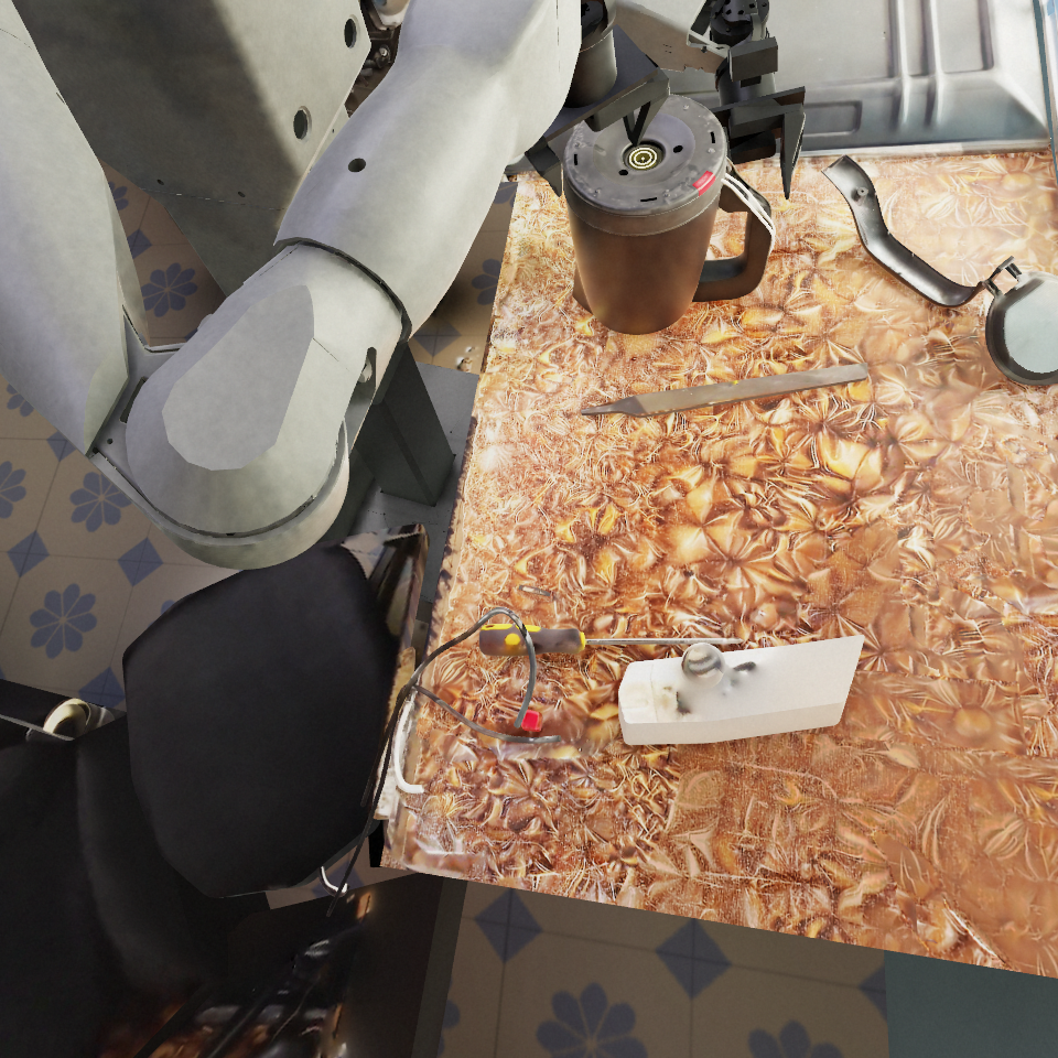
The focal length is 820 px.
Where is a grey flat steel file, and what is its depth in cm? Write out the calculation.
Pixel: (789, 386)
Edges: (582, 414), (867, 373)
Apparent size = √((867 − 582)² + (414 − 373)²) = 288 px
Real size ≈ 29.5 cm
Depth = focal length × real size ÷ apparent size = 820 × 29.5 ÷ 288 = 84.0 cm
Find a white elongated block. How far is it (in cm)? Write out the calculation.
Pixel: (706, 708)
Edges: (618, 697), (850, 685)
Apparent size = √((850 − 618)² + (697 − 685)²) = 232 px
Real size ≈ 20.0 cm
Depth = focal length × real size ÷ apparent size = 820 × 20.0 ÷ 232 = 70.7 cm
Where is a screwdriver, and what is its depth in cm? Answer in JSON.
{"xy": [552, 637], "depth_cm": 79.7}
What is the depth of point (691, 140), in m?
0.762
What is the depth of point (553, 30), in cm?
50.5
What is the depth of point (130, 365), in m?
0.434
